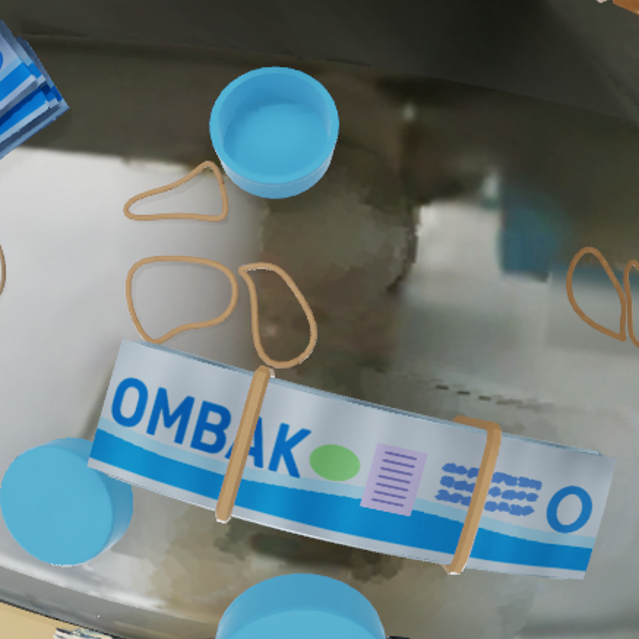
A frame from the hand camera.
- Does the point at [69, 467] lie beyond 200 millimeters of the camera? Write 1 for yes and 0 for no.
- 0
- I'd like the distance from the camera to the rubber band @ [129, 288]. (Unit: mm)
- The rubber band @ [129, 288] lies at roughly 151 millimeters from the camera.
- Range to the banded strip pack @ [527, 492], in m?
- Seen from the camera, the banded strip pack @ [527, 492] lies at a depth of 0.119 meters.
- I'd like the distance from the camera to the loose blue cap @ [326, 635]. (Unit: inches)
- From the lens, the loose blue cap @ [326, 635] is about 3.6 inches away.
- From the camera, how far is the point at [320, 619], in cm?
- The estimated depth of the point at [320, 619] from the camera is 9.1 centimeters.
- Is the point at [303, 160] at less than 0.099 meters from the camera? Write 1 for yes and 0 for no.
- 0
